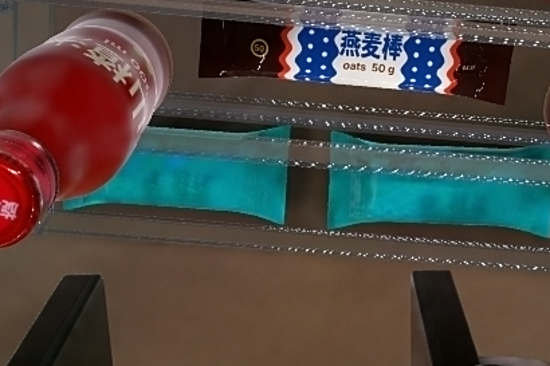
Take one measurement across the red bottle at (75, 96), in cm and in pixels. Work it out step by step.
Physical size ≈ 4.8 cm
Opposite edges: (24, 54), (136, 145)
Size in the image = √((136 − 24)² + (145 − 54)²) = 144 px
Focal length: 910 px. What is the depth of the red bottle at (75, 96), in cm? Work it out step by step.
Distance = focal length × physical size / size in the image = 910 × 4.8 / 144 = 30.3 cm
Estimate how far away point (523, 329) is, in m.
0.545
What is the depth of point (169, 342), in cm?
54.5
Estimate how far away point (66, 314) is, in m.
0.147
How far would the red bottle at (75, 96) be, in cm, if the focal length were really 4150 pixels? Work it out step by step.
Distance = focal length × physical size / size in the image = 4150 × 4.8 / 144 = 138.3 cm
